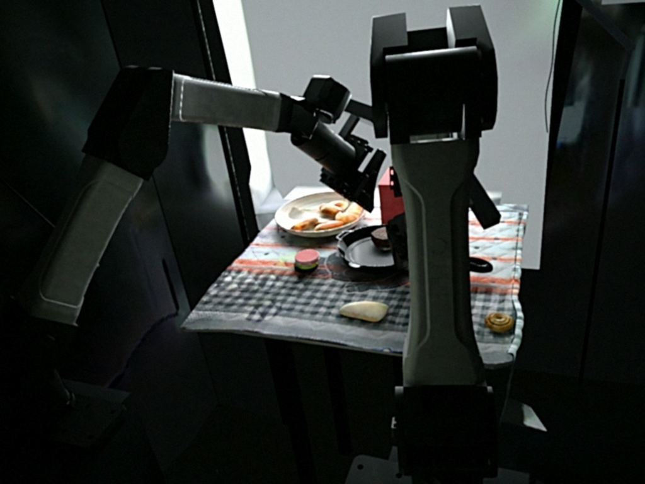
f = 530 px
How far is the golden brown round pastry at [502, 319] to the cream colored wedge at [376, 309]? Use a full sentence. Answer: The distance from the golden brown round pastry at [502, 319] to the cream colored wedge at [376, 309] is 6.9 in.
Camera-wise, the pink round disc at [310, 258] or the golden brown round pastry at [502, 319], which is closer? Use a full sentence. Answer: Comparing the pink round disc at [310, 258] and the golden brown round pastry at [502, 319], the smaller distance from the camera belongs to the golden brown round pastry.
How much further from the lens than the surface at [494, 116] is the surface at [360, 38]? Use a full sentence. Answer: Depth-wise, the surface at [360, 38] exceeds the surface at [494, 116] by 29.1 in.
please estimate depth for the surface at [71, 233]
Tell me briefly. Answer: The depth of the surface at [71, 233] is 24.0 in.
Say whether the cream colored wedge at [376, 309] is located less than 20 in from the camera that shot this. True or false? Answer: False.
How far is the pink round disc at [310, 258] located from the surface at [274, 69]? Use a full sentence. Answer: Going straight from the pink round disc at [310, 258] to the surface at [274, 69] covers 21.2 in.
